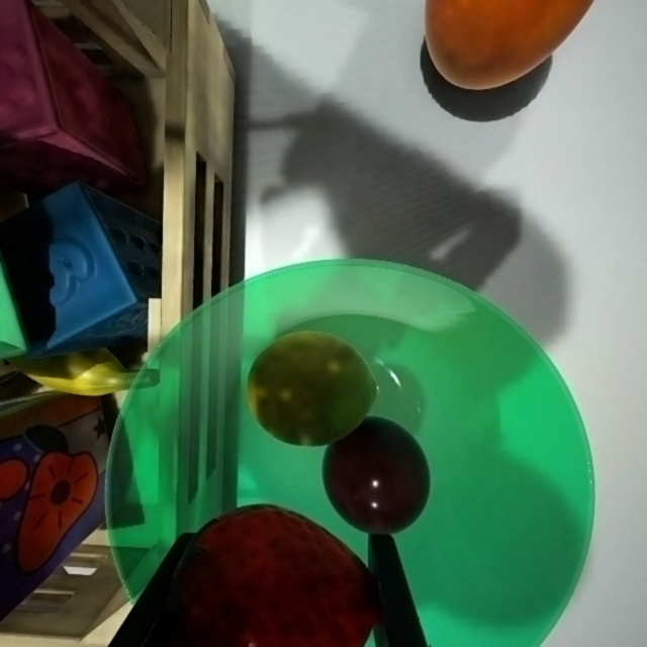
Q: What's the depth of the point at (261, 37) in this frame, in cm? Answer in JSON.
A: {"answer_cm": 16.1}
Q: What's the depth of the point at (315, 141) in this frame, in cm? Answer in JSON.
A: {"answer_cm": 16.2}
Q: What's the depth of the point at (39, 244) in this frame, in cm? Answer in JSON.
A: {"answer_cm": 11.3}
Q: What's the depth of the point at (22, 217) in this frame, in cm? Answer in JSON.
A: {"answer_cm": 11.0}
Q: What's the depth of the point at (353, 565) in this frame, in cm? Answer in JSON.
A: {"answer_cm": 6.8}
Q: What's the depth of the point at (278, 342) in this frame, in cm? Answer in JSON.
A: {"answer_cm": 13.1}
